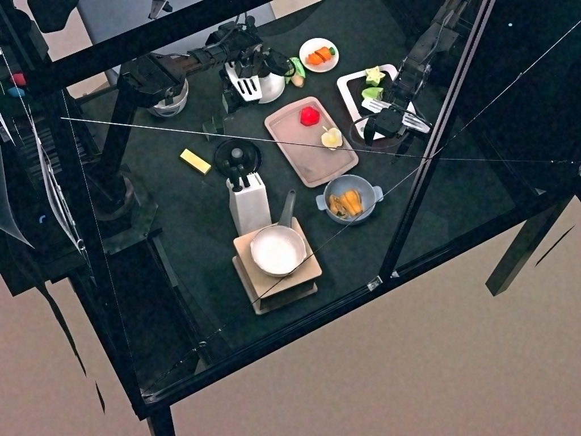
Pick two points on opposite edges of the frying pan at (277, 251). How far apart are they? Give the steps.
Real size ≈ 9.4 cm
Edges: (271, 225), (305, 251)
Size in the image = √((305 − 271)² + (251 − 225)²) = 43 px
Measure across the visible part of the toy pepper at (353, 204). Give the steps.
Real size ≈ 5.6 cm
Edges: (346, 192), (358, 212)
Size in the image = √((358 − 346)² + (212 − 192)²) = 23 px
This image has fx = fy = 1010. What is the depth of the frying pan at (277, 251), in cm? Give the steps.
Depth = focal length × real size ÷ size in the image = 1010 × 9.4 ÷ 43 = 220.8 cm
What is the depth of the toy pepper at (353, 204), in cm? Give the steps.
Depth = focal length × real size ÷ size in the image = 1010 × 5.6 ÷ 23 = 245.9 cm
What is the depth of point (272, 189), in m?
2.358
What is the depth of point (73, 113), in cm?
239.0
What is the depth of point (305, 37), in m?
2.543
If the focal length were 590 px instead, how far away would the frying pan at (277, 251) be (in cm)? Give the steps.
Depth = focal length × real size ÷ size in the image = 590 × 9.4 ÷ 43 = 129.0 cm
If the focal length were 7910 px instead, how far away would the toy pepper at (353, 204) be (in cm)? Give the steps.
Depth = focal length × real size ÷ size in the image = 7910 × 5.6 ÷ 23 = 1925.9 cm
